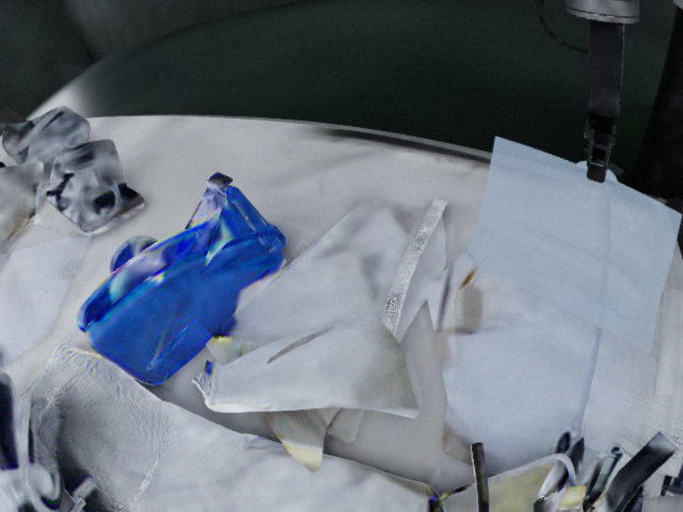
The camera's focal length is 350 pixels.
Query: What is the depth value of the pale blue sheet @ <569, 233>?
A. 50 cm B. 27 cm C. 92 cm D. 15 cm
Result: B. 27 cm
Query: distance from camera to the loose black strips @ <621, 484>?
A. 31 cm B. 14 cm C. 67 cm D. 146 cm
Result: B. 14 cm
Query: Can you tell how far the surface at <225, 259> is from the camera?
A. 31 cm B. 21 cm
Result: A. 31 cm
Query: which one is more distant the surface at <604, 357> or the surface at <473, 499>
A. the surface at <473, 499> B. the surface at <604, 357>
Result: B. the surface at <604, 357>
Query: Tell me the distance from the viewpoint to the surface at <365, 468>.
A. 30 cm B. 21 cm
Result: B. 21 cm
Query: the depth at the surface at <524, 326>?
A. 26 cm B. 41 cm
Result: A. 26 cm
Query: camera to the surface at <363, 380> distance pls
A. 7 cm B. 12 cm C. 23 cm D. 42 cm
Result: C. 23 cm
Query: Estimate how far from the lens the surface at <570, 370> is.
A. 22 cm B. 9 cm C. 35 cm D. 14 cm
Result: A. 22 cm
